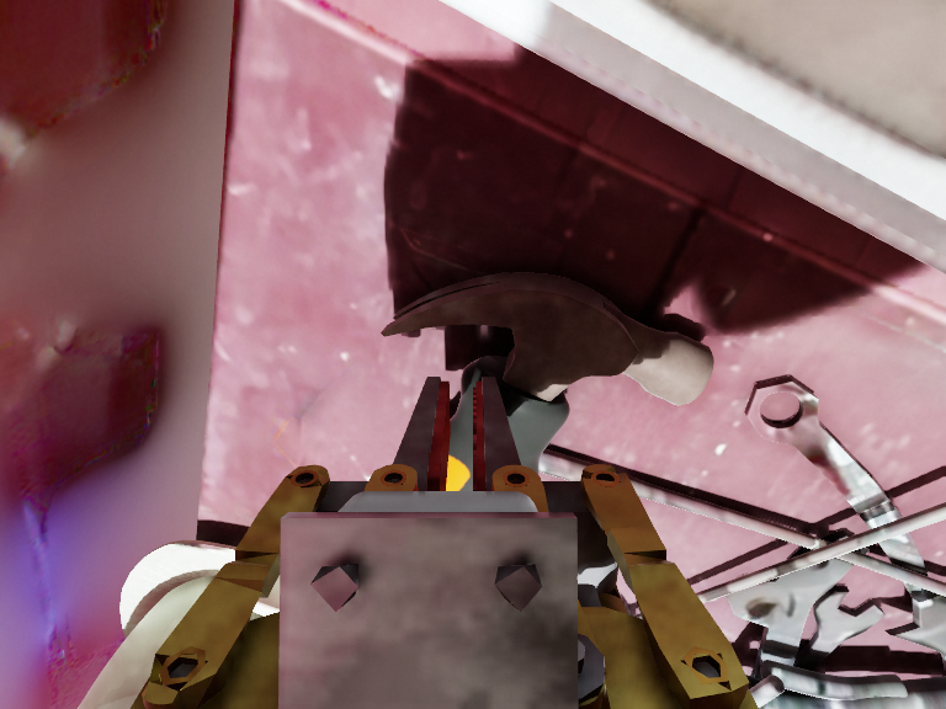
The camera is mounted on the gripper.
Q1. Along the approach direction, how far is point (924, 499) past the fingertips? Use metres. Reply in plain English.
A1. Roughly 0.008 m.

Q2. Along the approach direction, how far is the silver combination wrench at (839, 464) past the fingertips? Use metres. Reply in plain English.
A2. Roughly 0.009 m.

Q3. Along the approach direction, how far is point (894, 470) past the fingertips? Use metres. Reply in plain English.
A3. Roughly 0.010 m.

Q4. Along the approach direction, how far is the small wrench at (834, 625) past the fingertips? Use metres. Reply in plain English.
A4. Roughly 0.010 m.

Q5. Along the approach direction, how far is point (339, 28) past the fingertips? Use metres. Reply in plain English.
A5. Roughly 0.037 m.

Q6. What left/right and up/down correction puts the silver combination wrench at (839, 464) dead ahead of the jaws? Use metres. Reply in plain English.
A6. Move 0.144 m right and 0.028 m down.

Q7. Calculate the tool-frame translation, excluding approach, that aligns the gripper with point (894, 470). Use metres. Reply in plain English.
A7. It's 0.167 m right and 0.032 m down.

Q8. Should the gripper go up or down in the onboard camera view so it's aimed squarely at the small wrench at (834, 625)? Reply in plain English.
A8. I'd say down.

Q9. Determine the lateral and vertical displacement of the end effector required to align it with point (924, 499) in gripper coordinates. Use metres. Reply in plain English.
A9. Shift 0.181 m right and 0.044 m down.

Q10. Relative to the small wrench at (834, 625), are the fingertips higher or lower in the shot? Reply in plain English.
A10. The fingertips are higher in the shot.

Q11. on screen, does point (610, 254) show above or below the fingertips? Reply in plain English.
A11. In the photo, point (610, 254) is above the fingertips.

